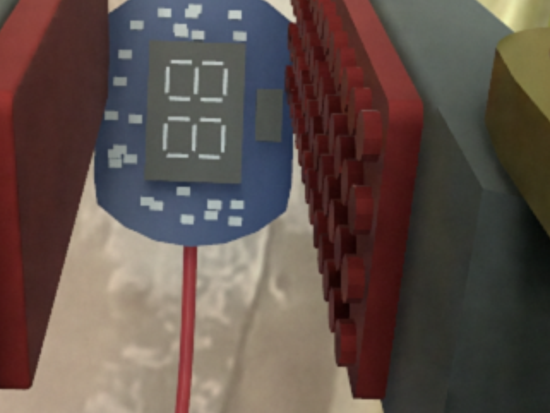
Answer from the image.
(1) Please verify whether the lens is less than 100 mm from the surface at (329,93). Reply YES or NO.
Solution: YES
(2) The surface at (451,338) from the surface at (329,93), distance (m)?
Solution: 0.032 m
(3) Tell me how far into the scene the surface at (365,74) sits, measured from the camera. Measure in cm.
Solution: 6.3 cm
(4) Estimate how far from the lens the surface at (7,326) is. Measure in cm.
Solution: 6.0 cm
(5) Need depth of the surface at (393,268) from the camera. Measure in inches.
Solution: 2.4 in
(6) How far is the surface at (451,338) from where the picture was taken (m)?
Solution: 0.049 m
